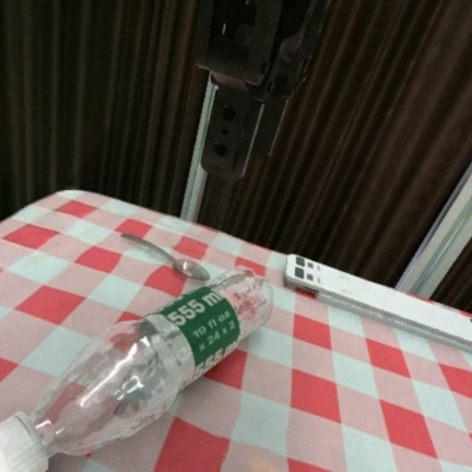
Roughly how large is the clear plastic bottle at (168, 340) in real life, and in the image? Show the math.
True size ≈ 18.8 cm
Edge pixels: (44, 447), (252, 269)
Apparent size = sqrt((252 - 44)^2 + (447 - 269)^2) = 274 px
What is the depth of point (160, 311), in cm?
23.1
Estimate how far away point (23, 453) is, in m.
0.15
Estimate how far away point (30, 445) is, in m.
0.15
